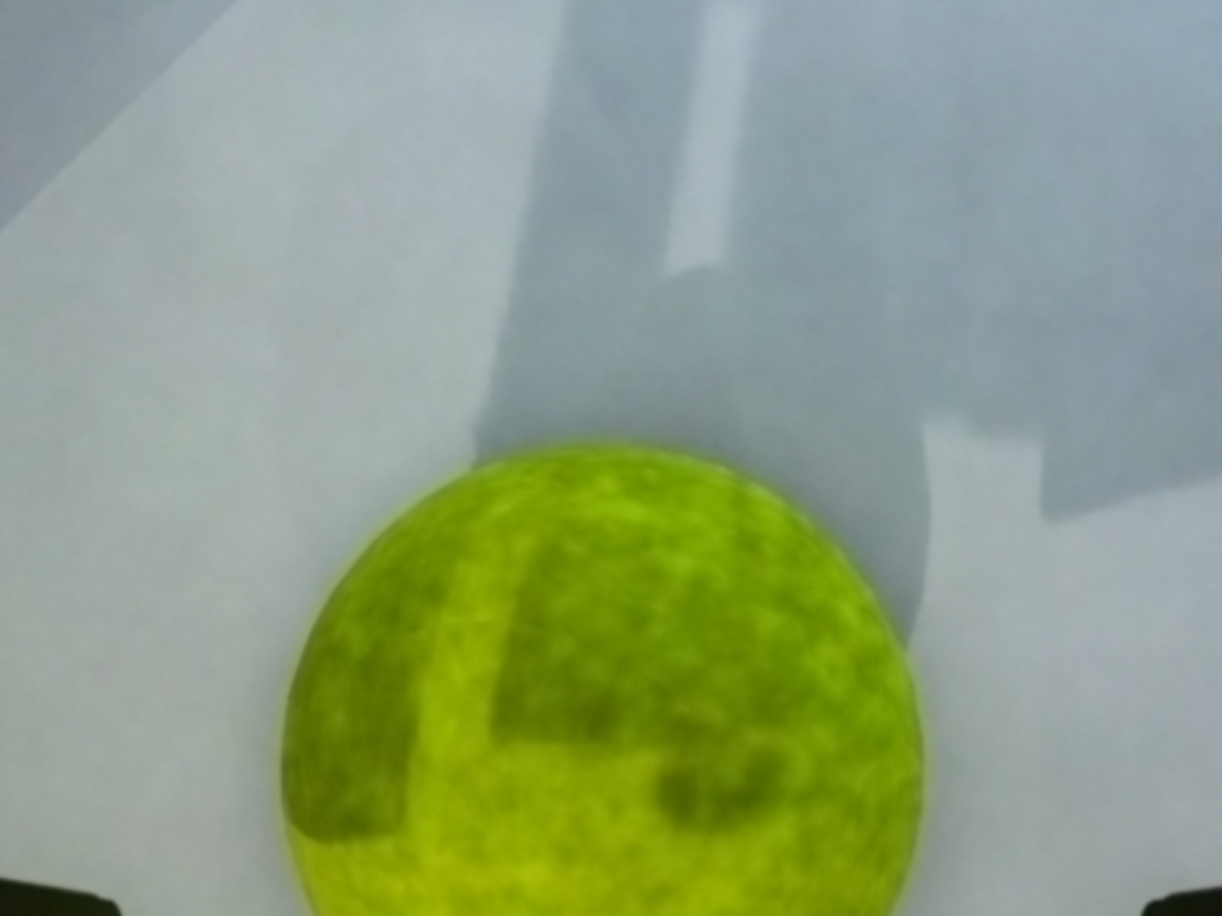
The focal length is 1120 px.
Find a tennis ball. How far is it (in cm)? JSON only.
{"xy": [546, 718], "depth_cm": 8.7}
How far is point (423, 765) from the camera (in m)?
0.089
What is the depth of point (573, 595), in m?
0.091
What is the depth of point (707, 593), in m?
0.092
